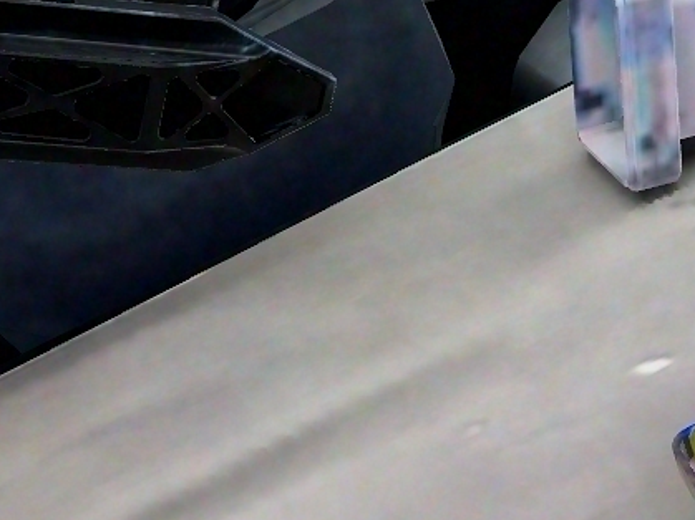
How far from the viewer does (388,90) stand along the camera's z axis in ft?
2.851

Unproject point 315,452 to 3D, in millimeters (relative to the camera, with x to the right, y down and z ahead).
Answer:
(-6, 35, 706)

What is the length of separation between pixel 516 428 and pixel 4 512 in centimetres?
9.8

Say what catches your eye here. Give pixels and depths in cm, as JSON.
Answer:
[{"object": "white plug housing", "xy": [636, 53], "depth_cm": 73.2}]

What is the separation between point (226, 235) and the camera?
859 mm

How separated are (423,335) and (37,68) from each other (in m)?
0.109

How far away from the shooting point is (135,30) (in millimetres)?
660

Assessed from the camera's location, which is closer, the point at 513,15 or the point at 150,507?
the point at 150,507

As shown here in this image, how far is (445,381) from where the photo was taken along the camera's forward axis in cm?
71.4

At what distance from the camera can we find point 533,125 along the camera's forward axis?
78.5cm

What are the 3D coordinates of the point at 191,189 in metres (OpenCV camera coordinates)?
(-0.034, -0.015, 0.853)

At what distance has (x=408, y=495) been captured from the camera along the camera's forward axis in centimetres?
68.6

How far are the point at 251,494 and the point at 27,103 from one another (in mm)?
93

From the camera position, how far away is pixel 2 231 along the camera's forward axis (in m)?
0.845

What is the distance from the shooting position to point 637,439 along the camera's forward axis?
68.1 centimetres

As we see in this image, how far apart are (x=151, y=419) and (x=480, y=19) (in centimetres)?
22.1

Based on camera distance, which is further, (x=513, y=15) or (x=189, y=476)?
(x=513, y=15)

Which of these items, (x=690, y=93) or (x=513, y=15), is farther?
(x=513, y=15)
